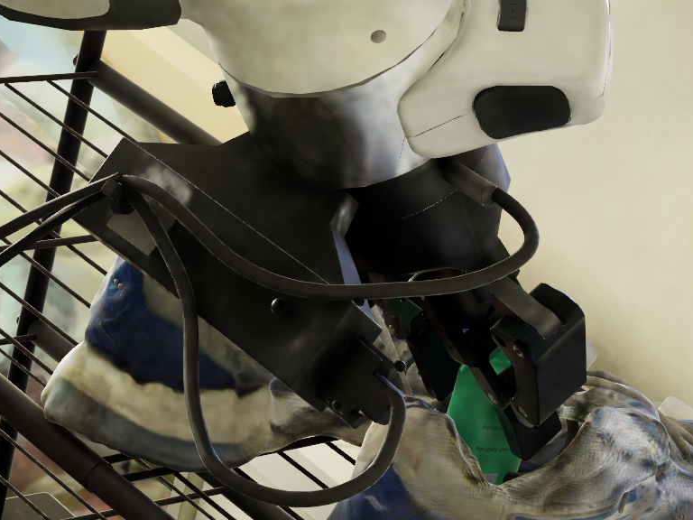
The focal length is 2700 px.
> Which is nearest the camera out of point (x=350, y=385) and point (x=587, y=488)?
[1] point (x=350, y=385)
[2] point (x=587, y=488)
[1]
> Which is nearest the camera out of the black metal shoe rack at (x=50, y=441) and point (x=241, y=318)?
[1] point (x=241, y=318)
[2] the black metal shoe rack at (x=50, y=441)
[1]
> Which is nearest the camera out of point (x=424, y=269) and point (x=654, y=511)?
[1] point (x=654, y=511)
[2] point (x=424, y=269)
[2]
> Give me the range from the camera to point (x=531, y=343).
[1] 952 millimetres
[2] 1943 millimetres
[1]
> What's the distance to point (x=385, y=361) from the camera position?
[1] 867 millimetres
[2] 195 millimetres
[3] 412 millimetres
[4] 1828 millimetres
[1]
